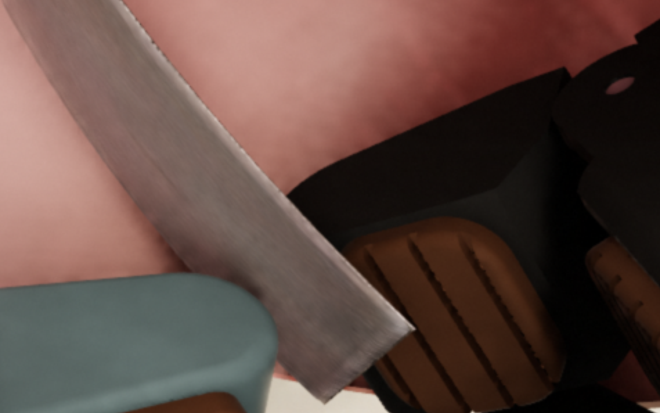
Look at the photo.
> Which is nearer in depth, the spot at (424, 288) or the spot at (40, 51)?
the spot at (424, 288)
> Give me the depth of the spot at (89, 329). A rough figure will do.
0.11 meters
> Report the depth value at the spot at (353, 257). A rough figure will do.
0.12 meters
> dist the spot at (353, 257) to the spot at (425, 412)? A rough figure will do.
0.02 meters
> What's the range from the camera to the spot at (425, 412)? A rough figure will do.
0.13 meters
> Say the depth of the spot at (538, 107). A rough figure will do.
0.12 meters
